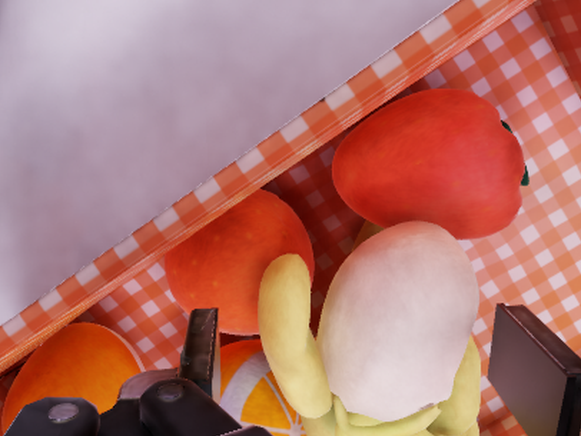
Please report the distance between the lens and the red plush strawberry near [475, 155]. Give it in meters.
0.175 metres

How far back from the lens is the banana toy near [407, 396]? Give it in meters.
0.174 metres

Would pixel [163, 398] be farther from the viewpoint than pixel [447, 365]? Answer yes or no.
no

Report the depth value at pixel [571, 428]. Give it in meters.
0.130 metres

Estimate how far from the lens pixel [292, 332] is. Give it in meters.
0.165 metres

what depth is pixel [482, 318] at
Give it in meters.
0.239 metres

